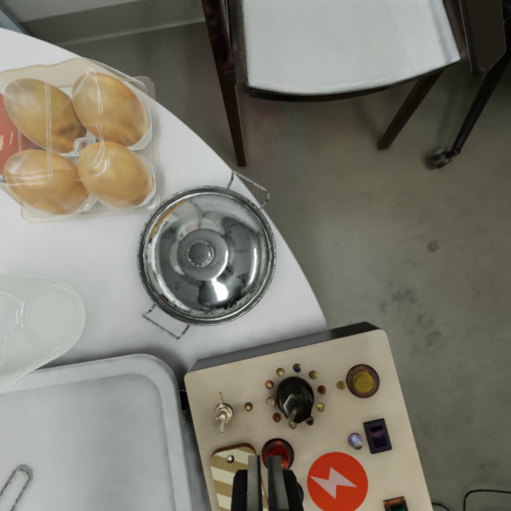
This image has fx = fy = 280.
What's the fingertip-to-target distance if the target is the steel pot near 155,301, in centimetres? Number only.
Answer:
12.2
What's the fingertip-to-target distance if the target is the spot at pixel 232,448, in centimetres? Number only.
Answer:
5.1
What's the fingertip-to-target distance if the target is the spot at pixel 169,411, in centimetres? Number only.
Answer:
8.2
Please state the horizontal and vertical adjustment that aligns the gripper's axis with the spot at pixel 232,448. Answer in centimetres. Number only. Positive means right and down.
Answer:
(-2.0, 1.6)
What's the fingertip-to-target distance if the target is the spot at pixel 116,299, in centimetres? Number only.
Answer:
17.0
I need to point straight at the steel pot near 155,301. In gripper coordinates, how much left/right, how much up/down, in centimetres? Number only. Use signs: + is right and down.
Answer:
(-7.5, -8.7)
